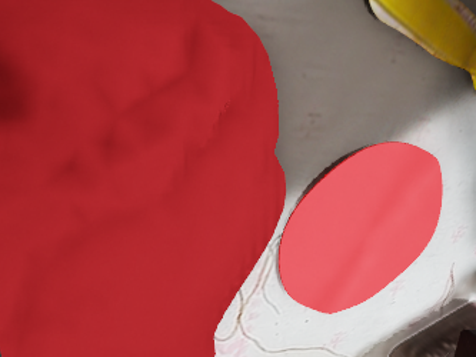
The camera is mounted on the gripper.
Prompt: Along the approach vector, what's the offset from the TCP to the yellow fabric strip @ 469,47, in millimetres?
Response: Roughly 153 mm.

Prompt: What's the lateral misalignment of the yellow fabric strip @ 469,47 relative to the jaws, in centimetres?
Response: Something like 10.4 cm right.

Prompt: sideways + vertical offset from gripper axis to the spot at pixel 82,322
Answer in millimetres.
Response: The sideways and vertical offset from the gripper's axis to the spot at pixel 82,322 is 56 mm left and 50 mm down.

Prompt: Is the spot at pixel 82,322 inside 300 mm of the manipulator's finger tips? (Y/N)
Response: Y

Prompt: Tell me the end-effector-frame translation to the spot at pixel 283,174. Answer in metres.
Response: Measured from the fingertips in the gripper frame, the spot at pixel 283,174 lies 0.022 m right, 0.010 m down and 0.121 m forward.

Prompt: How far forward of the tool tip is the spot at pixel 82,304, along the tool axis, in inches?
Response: Around 2.9 in to go.

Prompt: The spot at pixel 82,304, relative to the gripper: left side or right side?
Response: Going by the photo, left.

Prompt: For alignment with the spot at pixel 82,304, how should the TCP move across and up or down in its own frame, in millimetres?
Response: It's 55 mm left and 43 mm down in the gripper's frame.

